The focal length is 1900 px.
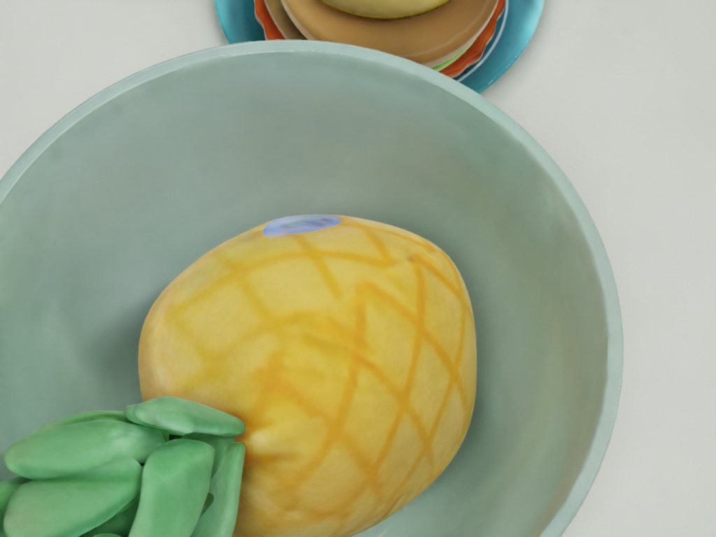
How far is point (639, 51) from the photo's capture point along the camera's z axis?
0.598m

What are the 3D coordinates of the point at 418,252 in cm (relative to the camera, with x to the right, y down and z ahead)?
(1.6, -0.4, 48.9)

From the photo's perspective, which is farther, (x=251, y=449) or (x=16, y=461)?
(x=251, y=449)

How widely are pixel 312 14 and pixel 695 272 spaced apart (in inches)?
5.41

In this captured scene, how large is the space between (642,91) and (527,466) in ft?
0.492

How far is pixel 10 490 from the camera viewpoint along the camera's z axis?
428 mm

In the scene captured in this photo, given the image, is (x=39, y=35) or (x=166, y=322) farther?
(x=39, y=35)

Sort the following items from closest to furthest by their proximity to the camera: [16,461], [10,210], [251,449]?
[16,461]
[251,449]
[10,210]

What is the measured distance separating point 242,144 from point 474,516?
0.119 meters

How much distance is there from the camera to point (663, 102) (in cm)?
59.0

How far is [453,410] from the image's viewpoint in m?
0.494

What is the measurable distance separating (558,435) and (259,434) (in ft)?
0.260

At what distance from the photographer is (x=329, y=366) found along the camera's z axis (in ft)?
1.497

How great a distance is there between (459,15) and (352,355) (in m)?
0.137

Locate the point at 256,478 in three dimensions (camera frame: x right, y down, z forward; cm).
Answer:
(-2.4, 5.1, 45.7)

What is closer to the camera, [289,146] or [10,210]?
[10,210]

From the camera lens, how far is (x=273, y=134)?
1.704ft

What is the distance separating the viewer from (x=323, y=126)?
516 millimetres

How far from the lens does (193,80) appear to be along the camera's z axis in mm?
499

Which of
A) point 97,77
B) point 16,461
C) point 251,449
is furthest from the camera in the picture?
point 97,77

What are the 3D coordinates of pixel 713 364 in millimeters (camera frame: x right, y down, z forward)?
(104, 28, 555)

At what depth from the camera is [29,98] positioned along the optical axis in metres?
0.595

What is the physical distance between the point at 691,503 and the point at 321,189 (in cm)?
13.7
